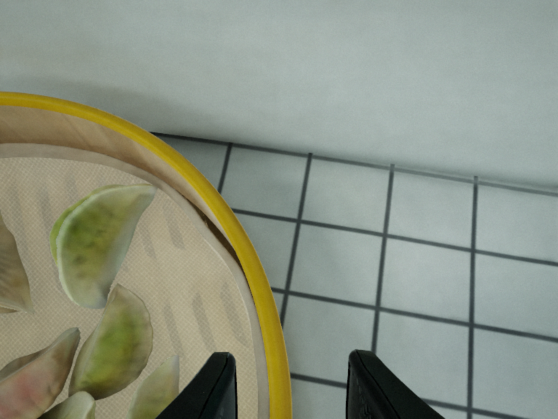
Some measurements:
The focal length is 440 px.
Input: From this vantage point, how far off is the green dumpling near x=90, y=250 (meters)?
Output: 0.189 m
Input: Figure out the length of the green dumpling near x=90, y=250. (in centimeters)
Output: 5.0 cm
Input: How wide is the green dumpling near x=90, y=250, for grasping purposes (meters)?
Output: 0.033 m
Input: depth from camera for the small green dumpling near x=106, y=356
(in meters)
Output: 0.176 m
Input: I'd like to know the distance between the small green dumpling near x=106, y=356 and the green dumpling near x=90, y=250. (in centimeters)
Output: 4.5 cm
